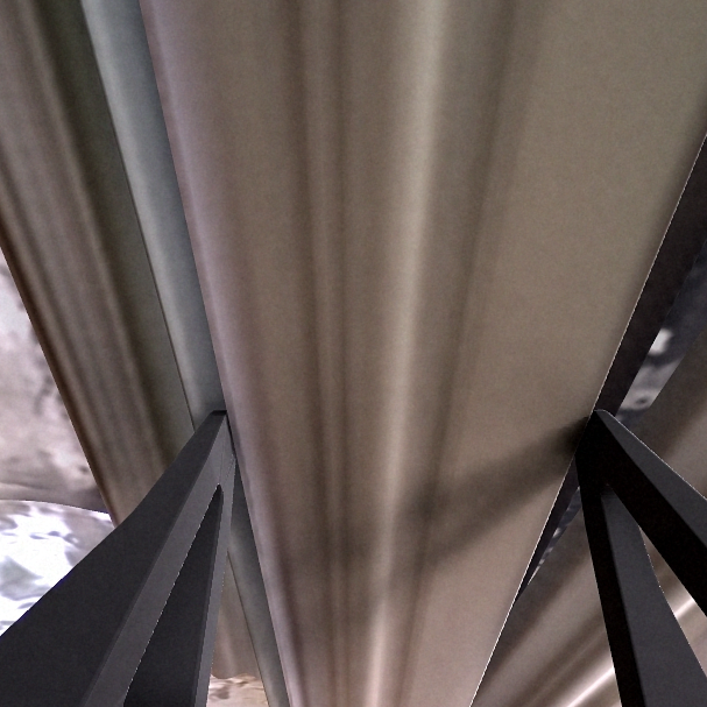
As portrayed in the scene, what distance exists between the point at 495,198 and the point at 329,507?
0.08 metres

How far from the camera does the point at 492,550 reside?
0.15 metres

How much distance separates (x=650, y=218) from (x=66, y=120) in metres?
0.10

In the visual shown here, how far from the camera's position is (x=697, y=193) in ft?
0.41

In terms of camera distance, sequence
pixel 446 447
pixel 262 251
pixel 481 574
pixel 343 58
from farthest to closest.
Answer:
1. pixel 481 574
2. pixel 446 447
3. pixel 262 251
4. pixel 343 58

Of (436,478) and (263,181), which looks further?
(436,478)

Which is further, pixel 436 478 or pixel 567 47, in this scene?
pixel 436 478

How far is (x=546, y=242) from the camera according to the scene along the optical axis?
9.0cm

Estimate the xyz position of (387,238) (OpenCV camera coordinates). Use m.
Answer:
(0.005, -0.017, 0.087)

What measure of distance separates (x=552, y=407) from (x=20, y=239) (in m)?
0.12

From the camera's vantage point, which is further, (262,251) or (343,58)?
(262,251)

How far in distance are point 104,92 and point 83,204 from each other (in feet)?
0.13

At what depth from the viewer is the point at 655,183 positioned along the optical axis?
0.09 meters

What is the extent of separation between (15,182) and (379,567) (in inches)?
4.84

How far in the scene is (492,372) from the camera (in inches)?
4.25

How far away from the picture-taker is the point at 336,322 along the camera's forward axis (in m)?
0.10

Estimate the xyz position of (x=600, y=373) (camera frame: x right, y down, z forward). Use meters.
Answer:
(0.047, 0.004, 0.112)

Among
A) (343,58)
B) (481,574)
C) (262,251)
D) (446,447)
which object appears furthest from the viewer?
(481,574)

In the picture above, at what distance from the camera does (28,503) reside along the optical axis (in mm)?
210

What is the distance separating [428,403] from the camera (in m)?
0.12

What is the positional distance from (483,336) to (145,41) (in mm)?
67

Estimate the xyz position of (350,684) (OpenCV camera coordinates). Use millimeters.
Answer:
(-1, 119, 211)

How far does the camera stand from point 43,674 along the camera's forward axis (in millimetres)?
65
